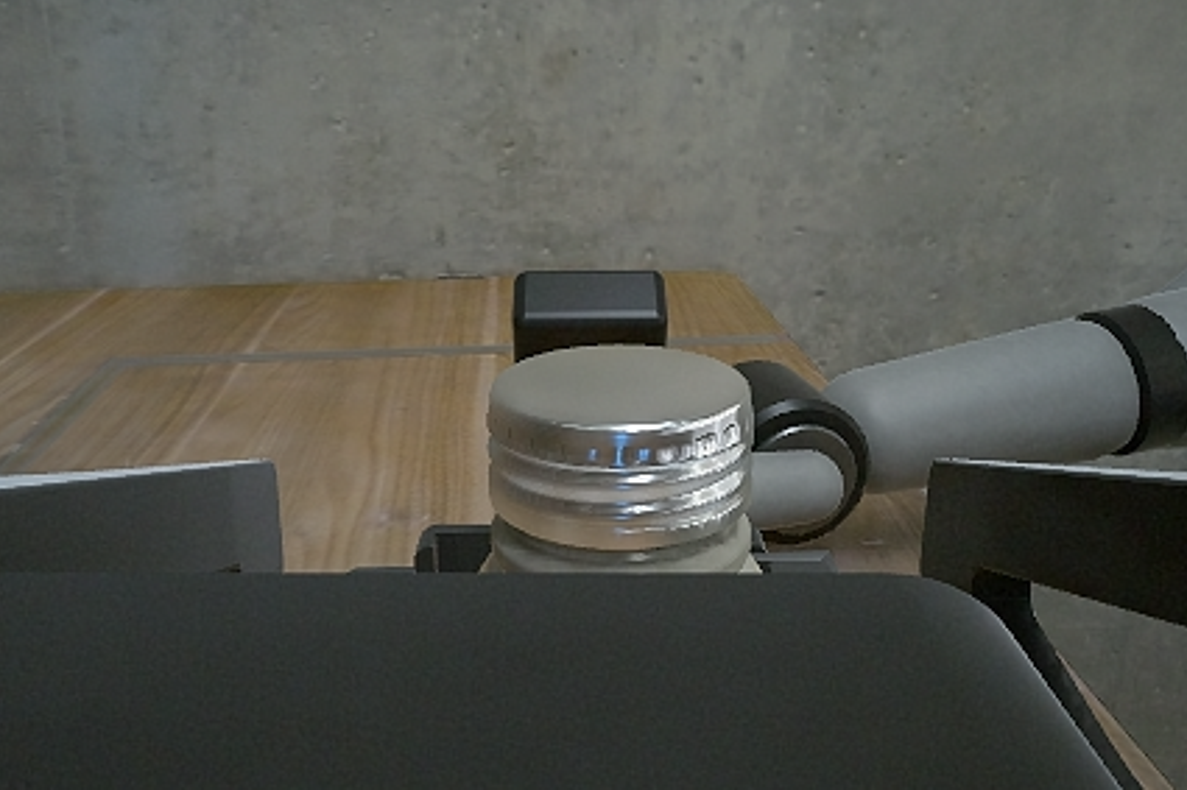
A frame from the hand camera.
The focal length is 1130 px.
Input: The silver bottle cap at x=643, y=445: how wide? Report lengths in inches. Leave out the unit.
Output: 1.4
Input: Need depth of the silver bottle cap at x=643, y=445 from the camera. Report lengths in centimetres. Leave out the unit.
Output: 14.5
